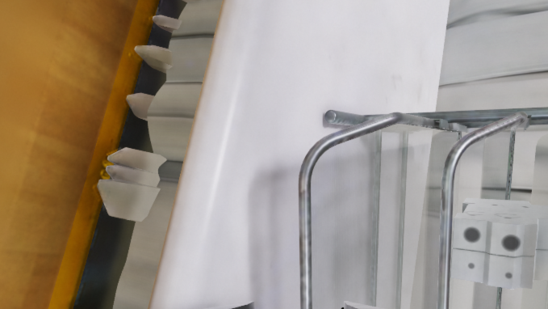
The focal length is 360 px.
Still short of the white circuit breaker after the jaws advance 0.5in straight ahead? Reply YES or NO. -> YES
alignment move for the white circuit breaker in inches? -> right: 4.2in, up: 0.5in
